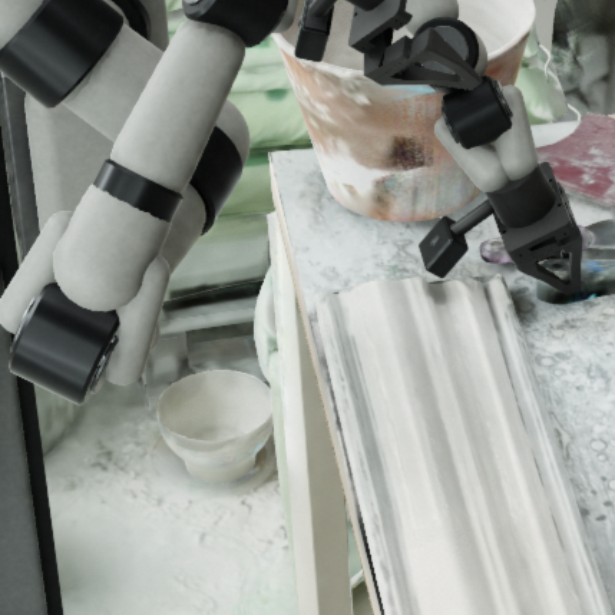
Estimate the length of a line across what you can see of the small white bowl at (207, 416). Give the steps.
True size ~ 15.2 cm
Edge pixels: (215, 370), (215, 482)
Apparent size = 482 - 370 = 112 px
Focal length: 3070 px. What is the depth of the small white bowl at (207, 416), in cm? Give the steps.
Depth = focal length * true size / apparent size = 3070 * 15.2 / 112 = 416.6 cm
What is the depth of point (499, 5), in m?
3.036
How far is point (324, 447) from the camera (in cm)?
325.6
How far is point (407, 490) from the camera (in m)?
2.626
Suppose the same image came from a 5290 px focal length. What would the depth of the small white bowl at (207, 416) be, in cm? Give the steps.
Depth = focal length * true size / apparent size = 5290 * 15.2 / 112 = 717.9 cm
